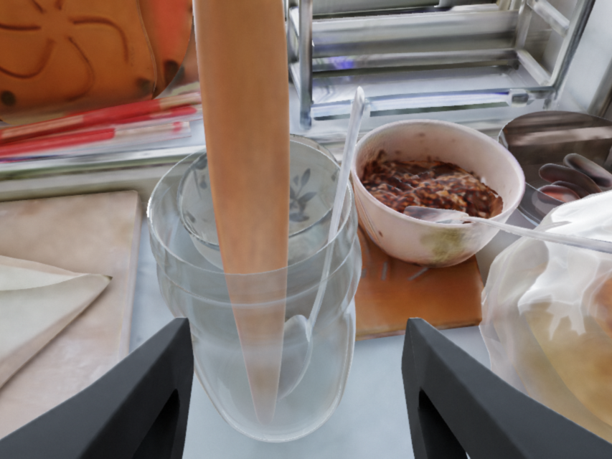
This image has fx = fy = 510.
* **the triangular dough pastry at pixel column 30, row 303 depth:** 29.8 centimetres
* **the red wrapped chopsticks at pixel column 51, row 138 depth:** 40.1 centimetres
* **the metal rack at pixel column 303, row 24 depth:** 36.2 centimetres
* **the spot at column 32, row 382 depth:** 27.8 centimetres
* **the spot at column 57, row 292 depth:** 30.6 centimetres
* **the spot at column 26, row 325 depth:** 29.2 centimetres
